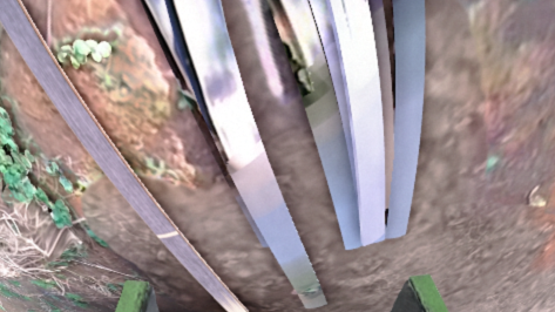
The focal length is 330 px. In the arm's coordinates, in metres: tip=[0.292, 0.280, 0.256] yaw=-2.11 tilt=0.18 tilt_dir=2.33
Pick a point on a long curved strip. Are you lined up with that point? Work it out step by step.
Long curved strip: pixel (204, 55)
Going straight down, the gripper lands at: (269, 76)
Gap right in the picture ~ -0.043 m
Gap up in the picture ~ 0.025 m
Picture right, in the arm's axes = (cos(yaw), sin(yaw)) = (cos(-2.11), sin(-2.11)) = (-0.513, -0.858)
Picture up, in the arm's axes = (-sin(yaw), cos(yaw)) = (0.858, -0.513)
Move = gap right * picture right + gap up * picture up = -0.043 * (-0.513, -0.858) + 0.025 * (0.858, -0.513) = (0.044, 0.024) m
Target = tip + move = (0.292, 0.280) + (0.044, 0.024) = (0.336, 0.304) m
Distance to move = sqrt(0.044**2 + 0.024**2) = 0.050 m
Lined up (within 0.02 m)? 0.050 >= 0.02, so no
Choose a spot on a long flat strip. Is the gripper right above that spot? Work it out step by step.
Long flat strip: pixel (18, 14)
Going straight down, the gripper lands at: (269, 76)
Gap right in the picture ~ -0.190 m
Gap up in the picture ~ 0.065 m
Picture right, in the arm's axes = (cos(yaw), sin(yaw)) = (cos(-2.11), sin(-2.11)) = (-0.513, -0.858)
Picture up, in the arm's axes = (-sin(yaw), cos(yaw)) = (0.858, -0.513)
Move = gap right * picture right + gap up * picture up = -0.190 * (-0.513, -0.858) + 0.065 * (0.858, -0.513) = (0.153, 0.130) m
Target = tip + move = (0.292, 0.280) + (0.153, 0.130) = (0.445, 0.410) m
Distance to move = sqrt(0.153**2 + 0.130**2) = 0.201 m
Lined up (within 0.02 m)? 0.201 >= 0.02, so no
